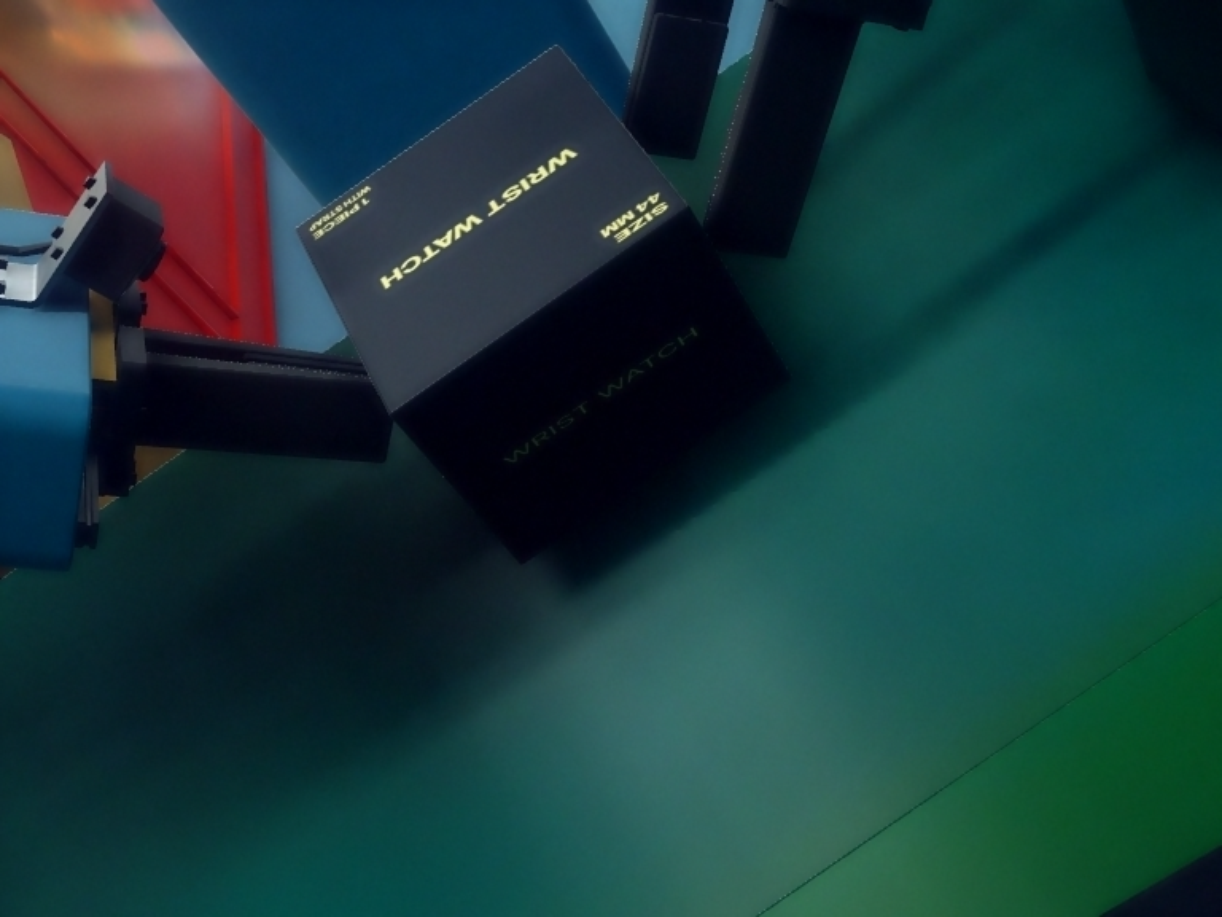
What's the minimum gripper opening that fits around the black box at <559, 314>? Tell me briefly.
3.6in or so.
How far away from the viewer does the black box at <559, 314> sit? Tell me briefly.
The black box at <559, 314> sits about 18.8in away.
